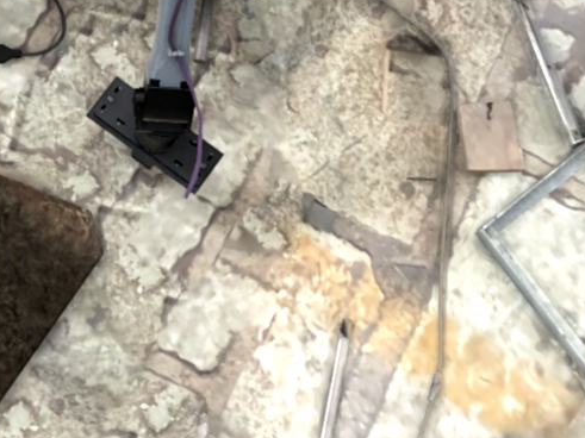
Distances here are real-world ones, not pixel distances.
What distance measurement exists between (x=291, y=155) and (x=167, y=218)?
246 millimetres

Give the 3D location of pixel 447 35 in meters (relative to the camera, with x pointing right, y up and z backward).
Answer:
(0.286, 0.341, -2.004)

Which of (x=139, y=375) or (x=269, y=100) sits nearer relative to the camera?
(x=139, y=375)

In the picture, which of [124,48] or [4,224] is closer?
[4,224]

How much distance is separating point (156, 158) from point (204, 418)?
16.81 inches

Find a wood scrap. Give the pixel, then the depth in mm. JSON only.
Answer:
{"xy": [498, 149], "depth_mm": 1961}

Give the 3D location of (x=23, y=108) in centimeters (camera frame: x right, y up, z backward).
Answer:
(-44.5, 18.2, -178.2)

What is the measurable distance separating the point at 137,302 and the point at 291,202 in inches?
12.42

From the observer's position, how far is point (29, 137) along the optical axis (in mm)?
1775

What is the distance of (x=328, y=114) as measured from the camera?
1.92 metres

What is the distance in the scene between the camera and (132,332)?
69.03 inches

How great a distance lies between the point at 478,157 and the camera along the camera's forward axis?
76.66 inches

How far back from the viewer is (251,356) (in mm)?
1794

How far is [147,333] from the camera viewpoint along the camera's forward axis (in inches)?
69.24

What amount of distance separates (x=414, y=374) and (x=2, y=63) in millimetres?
865

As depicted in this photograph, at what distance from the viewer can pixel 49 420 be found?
1.69 meters

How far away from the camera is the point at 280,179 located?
6.133 ft
